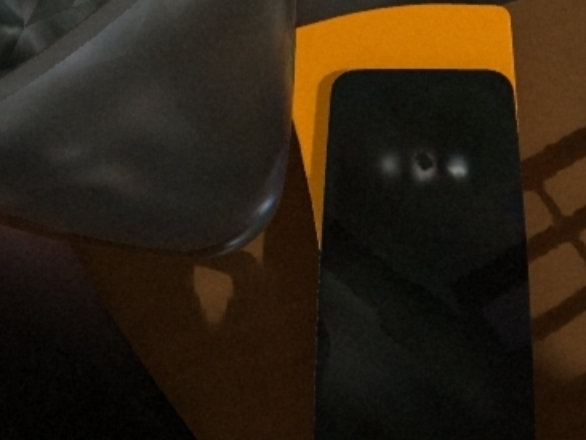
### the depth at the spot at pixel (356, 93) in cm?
21.6 cm.

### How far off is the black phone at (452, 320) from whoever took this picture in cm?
That's 18.3 cm.

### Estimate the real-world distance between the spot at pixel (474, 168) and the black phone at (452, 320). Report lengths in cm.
Somewhere around 5.5 cm.

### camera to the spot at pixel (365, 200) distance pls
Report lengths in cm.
20.2 cm from the camera.

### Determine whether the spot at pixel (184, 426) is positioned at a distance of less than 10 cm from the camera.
no

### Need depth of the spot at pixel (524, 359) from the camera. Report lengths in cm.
Roughly 17.5 cm from the viewpoint.

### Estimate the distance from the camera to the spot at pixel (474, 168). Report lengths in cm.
19.8 cm.

